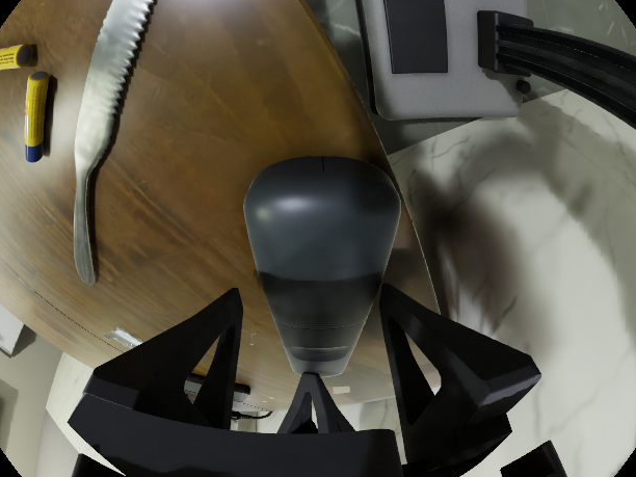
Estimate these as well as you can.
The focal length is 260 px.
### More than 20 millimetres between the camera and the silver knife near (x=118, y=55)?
Yes

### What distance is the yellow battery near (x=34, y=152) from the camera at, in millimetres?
Its depth is about 64 millimetres.

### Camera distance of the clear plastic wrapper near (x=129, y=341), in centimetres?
The depth is 21.7 centimetres.

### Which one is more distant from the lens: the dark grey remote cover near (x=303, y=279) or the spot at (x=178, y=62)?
The dark grey remote cover near (x=303, y=279) is the more distant one.

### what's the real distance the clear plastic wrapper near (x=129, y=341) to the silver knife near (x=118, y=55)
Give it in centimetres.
About 27.4 centimetres apart.

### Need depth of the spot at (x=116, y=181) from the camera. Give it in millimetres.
Close to 89 millimetres.

